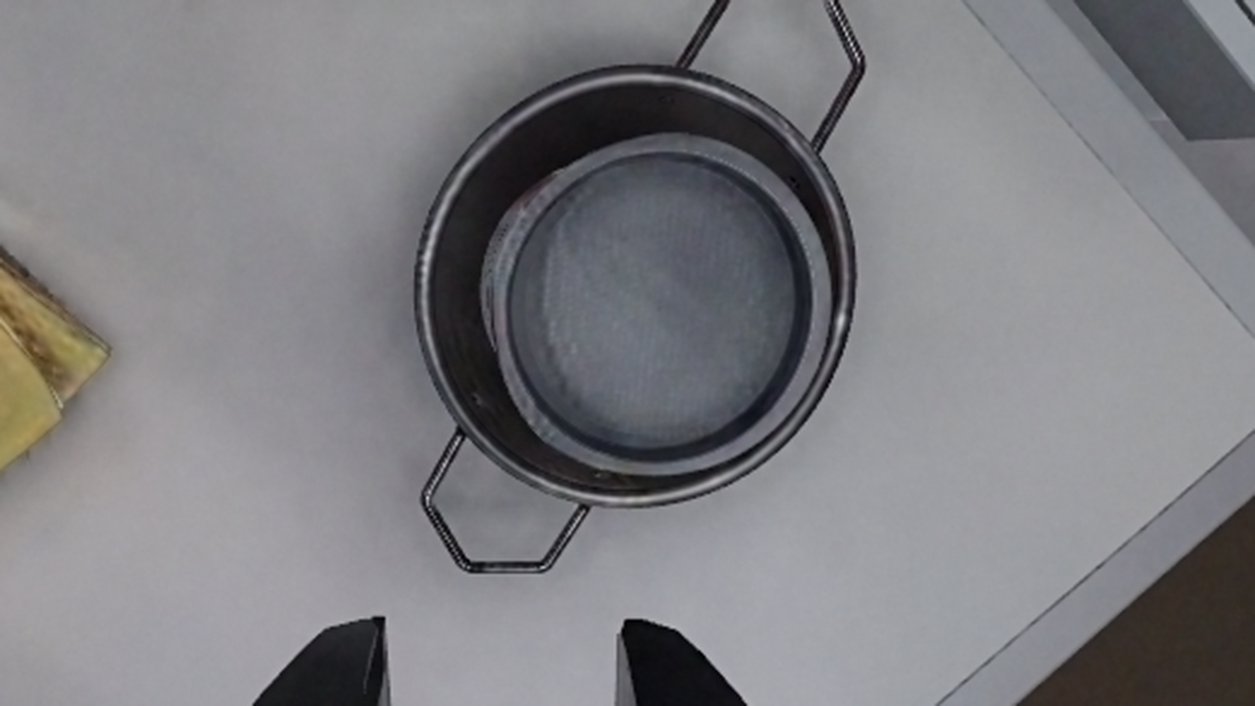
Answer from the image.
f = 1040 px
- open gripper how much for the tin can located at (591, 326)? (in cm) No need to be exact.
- Looks like 7 cm.
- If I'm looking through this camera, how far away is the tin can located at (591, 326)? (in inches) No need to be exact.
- Around 8 in.
